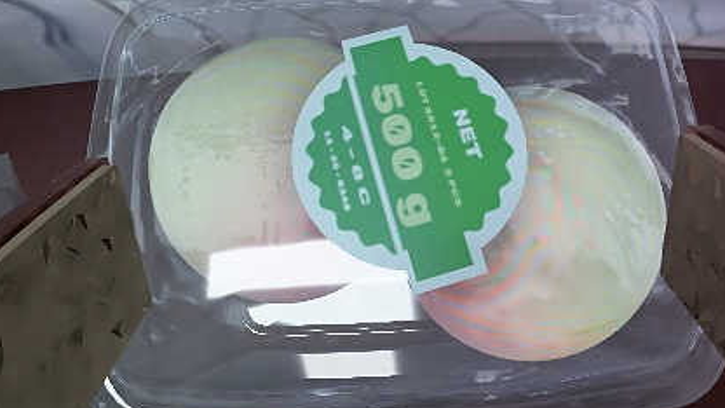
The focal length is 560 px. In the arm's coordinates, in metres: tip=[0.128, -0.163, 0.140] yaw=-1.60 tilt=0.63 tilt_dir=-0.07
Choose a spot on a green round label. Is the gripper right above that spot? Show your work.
Green round label: pixel (413, 140)
Spot straight below the gripper: (399, 260)
Error right in the picture ≈ 0.004 m
Error up in the picture ≈ 0.026 m
Picture right, in the arm's axes = (cos(yaw), sin(yaw)) = (cos(-1.60), sin(-1.60)) = (-0.029, -1.000)
Picture up, in the arm's axes = (-sin(yaw), cos(yaw)) = (1.000, -0.029)
Move = error right * picture right + error up * picture up = 0.004 * (-0.029, -1.000) + 0.026 * (1.000, -0.029) = (0.026, -0.005) m
New position = tip + move = (0.128, -0.163) + (0.026, -0.005) = (0.154, -0.168) m
Length of the move = sqrt(0.026^2 + (-0.005)^2) = 0.026 m
Lined up (within 0.02 m)? 0.026 >= 0.02, so no
